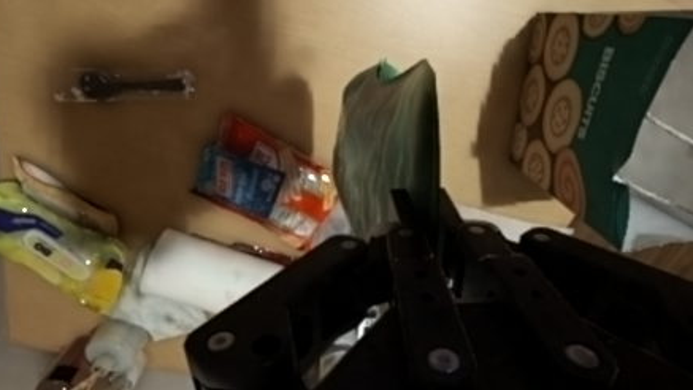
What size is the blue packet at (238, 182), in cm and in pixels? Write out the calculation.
True span: about 11.9 cm
Edges: (200, 168), (277, 196)
Span in the image = sqrt((277 - 200)^2 + (196 - 168)^2) = 82 px
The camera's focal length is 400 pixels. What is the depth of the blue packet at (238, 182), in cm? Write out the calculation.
Distance = focal length * true span / span in the image = 400 * 11.9 / 82 = 58.0 cm
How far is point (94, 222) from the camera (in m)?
0.611
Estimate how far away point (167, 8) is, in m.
0.511
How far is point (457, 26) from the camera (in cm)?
54.2
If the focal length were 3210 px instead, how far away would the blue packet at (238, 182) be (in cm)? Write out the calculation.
Distance = focal length * true span / span in the image = 3210 * 11.9 / 82 = 465.8 cm
